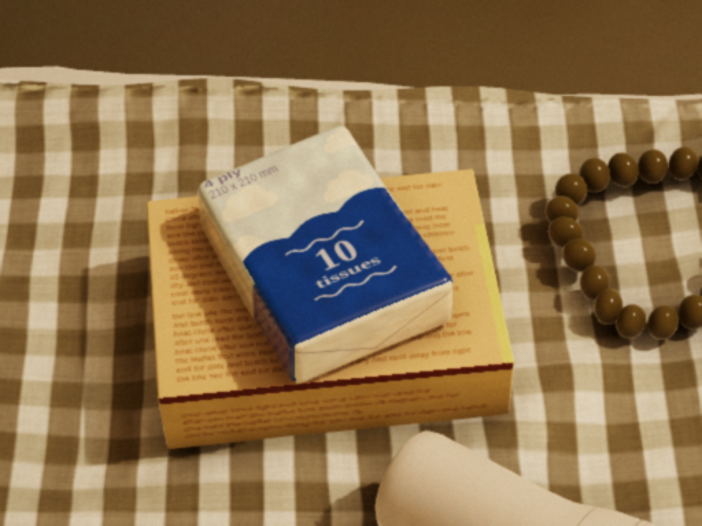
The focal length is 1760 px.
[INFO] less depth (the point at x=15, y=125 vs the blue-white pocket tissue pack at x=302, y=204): The blue-white pocket tissue pack at x=302, y=204
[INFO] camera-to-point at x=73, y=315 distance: 57.4 cm
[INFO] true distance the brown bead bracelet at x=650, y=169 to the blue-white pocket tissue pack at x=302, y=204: 12.8 cm
